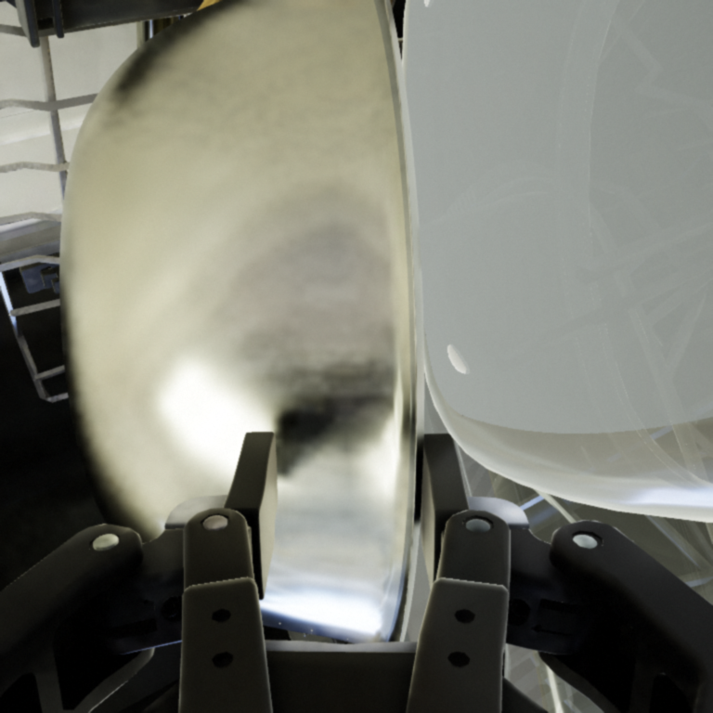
What's the distance to point 356,108 from the camera position in cm? Answer: around 19.0 centimetres
What's the distance to point 97,372 from the camera position in cm? Answer: around 20.4 centimetres
What's the distance to point 433,592 from the camera position in cm? Answer: around 11.5 centimetres
What's the distance to point 105,628 from the camera position in cm? Answer: around 13.7 centimetres
What's the distance to point 76,25 from the camera position in cm? Answer: around 28.3 centimetres
